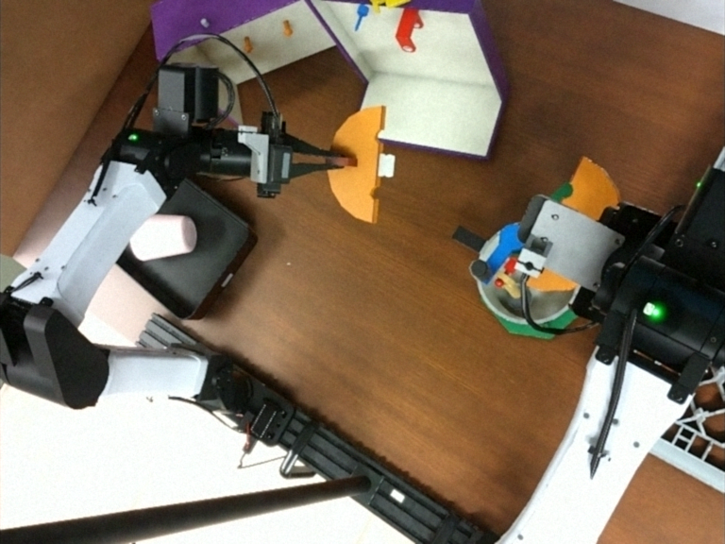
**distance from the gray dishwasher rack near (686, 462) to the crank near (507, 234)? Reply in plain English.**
I'd say 35.9 centimeters.

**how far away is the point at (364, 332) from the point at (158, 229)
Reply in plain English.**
Straight line: 37.1 centimeters.

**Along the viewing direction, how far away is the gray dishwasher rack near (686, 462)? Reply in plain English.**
That's 89.0 centimeters.

